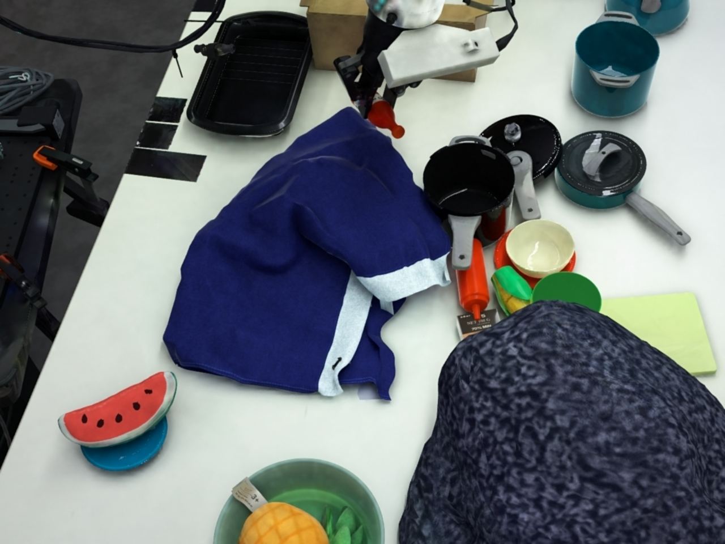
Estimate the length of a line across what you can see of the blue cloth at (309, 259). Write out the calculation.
Real size: about 25.6 cm
Edge pixels: (218, 213), (401, 305)
Apparent size = sqrt((401 - 218)^2 + (305 - 213)^2) = 205 px
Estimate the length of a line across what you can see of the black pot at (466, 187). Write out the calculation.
Real size: about 14.2 cm
Edge pixels: (452, 139), (493, 242)
Apparent size = sqrt((493 - 452)^2 + (242 - 139)^2) = 111 px
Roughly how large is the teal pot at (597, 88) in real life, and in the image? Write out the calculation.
Real size: about 15.0 cm
Edge pixels: (600, 116), (626, 12)
Apparent size = sqrt((626 - 600)^2 + (116 - 12)^2) = 107 px
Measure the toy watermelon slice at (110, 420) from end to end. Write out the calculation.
Real size: about 12.4 cm
Edge pixels: (69, 439), (176, 392)
Apparent size = sqrt((176 - 69)^2 + (439 - 392)^2) = 117 px
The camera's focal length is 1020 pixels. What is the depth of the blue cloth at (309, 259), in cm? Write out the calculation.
Depth = focal length * real size / apparent size = 1020 * 25.6 / 205 = 127.4 cm
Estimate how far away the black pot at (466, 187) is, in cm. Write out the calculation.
Depth = focal length * real size / apparent size = 1020 * 14.2 / 111 = 130.5 cm
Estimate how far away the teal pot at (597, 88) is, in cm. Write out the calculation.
Depth = focal length * real size / apparent size = 1020 * 15.0 / 107 = 143.0 cm
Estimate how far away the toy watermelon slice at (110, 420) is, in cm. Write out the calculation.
Depth = focal length * real size / apparent size = 1020 * 12.4 / 117 = 108.1 cm
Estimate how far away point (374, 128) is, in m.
1.36
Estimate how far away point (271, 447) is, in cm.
115.1
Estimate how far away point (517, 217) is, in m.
1.32
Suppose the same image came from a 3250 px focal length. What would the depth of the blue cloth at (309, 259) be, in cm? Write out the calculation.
Depth = focal length * real size / apparent size = 3250 * 25.6 / 205 = 405.9 cm
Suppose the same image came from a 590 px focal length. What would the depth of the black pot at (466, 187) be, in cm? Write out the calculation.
Depth = focal length * real size / apparent size = 590 * 14.2 / 111 = 75.5 cm
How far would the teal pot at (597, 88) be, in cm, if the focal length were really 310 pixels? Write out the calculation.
Depth = focal length * real size / apparent size = 310 * 15.0 / 107 = 43.5 cm
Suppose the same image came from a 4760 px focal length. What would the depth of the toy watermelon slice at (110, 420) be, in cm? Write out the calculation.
Depth = focal length * real size / apparent size = 4760 * 12.4 / 117 = 504.5 cm
